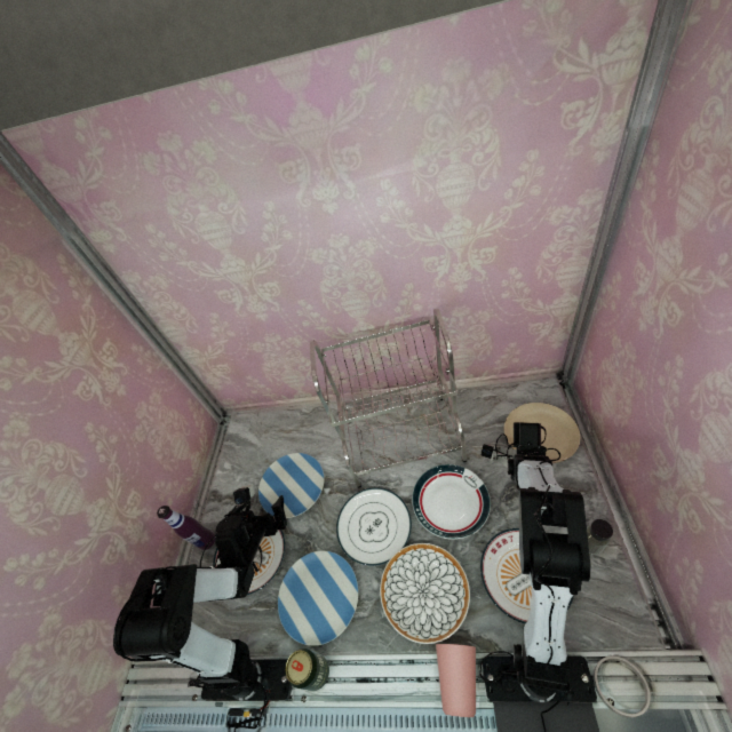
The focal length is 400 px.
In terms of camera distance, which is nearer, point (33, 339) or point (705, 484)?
point (705, 484)

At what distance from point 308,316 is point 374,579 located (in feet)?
2.31

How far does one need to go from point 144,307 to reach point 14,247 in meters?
0.32

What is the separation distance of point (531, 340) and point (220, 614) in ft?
3.67

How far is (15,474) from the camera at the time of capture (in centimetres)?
76.6

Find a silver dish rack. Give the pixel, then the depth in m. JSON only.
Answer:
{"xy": [342, 435], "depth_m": 1.063}

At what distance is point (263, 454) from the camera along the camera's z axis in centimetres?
128.5

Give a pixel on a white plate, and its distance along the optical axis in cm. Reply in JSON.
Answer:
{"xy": [416, 597], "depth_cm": 93.0}

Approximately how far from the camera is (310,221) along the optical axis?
35.92 inches

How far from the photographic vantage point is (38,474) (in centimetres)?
80.8

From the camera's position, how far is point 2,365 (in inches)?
30.17

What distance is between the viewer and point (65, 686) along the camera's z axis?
80.7cm

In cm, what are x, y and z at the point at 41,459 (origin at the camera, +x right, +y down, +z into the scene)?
(-66.4, 19.1, 81.9)

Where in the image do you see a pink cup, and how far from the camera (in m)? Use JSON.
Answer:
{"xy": [454, 671], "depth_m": 0.776}

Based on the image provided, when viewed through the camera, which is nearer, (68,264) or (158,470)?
(68,264)

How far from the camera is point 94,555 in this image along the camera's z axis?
0.91 meters

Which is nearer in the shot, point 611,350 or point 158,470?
point 611,350

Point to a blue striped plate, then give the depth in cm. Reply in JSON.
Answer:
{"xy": [321, 596], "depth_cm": 97.4}

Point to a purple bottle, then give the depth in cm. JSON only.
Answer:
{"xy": [183, 528], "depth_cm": 101.3}

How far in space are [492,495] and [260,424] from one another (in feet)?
2.55

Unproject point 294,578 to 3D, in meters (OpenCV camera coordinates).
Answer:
(-0.181, 0.538, 1.014)

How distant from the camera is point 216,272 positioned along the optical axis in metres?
1.02
